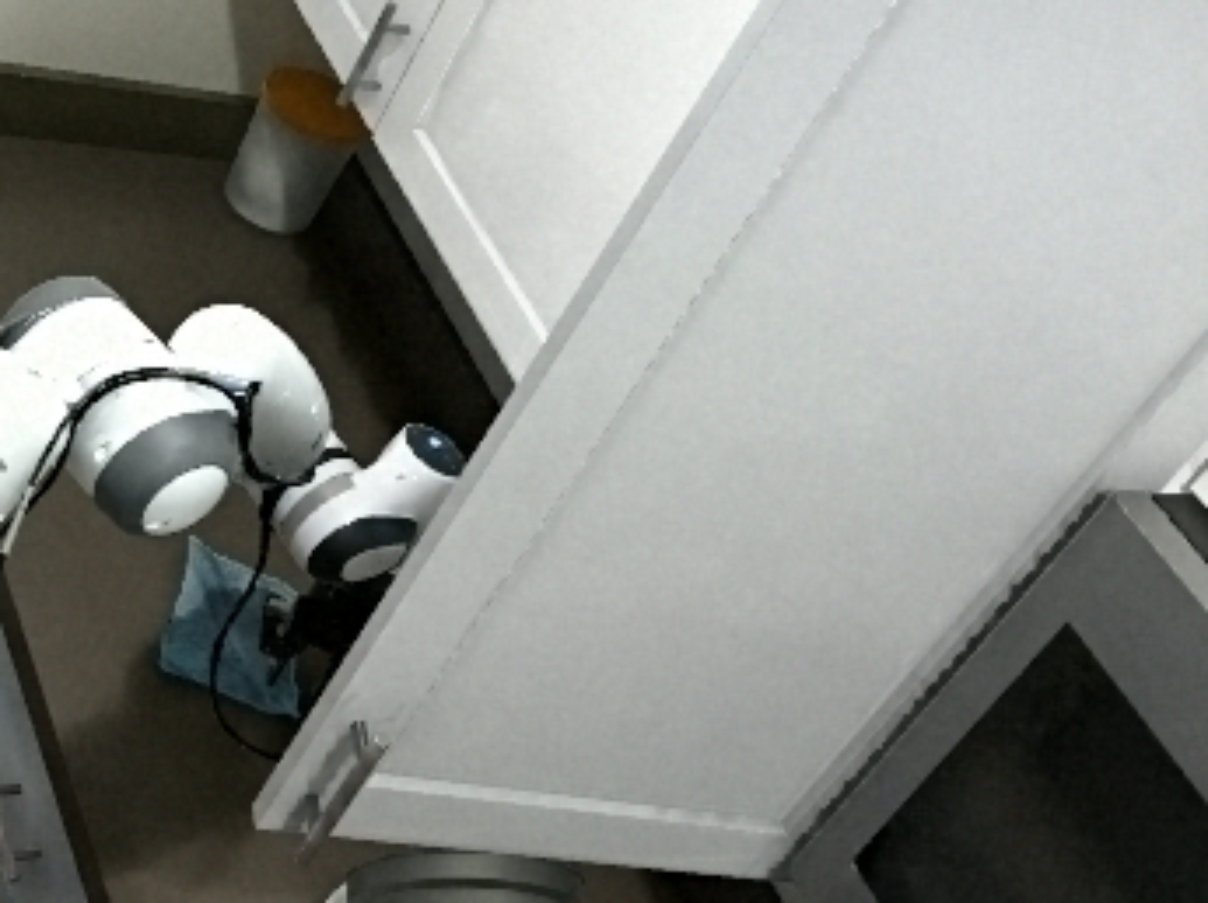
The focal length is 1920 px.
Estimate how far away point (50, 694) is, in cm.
184.0
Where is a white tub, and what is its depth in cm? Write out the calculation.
Location: (288, 113)
Edge pixels: (258, 223), (331, 77)
Span in pixels = √((331 - 258)² + (223 - 77)²) = 163 px
Real span ≈ 22.4 cm
Depth = focal length · real span / span in pixels = 1920 · 22.4 / 163 = 263.9 cm
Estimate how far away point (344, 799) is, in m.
1.199
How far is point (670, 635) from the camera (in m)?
1.234
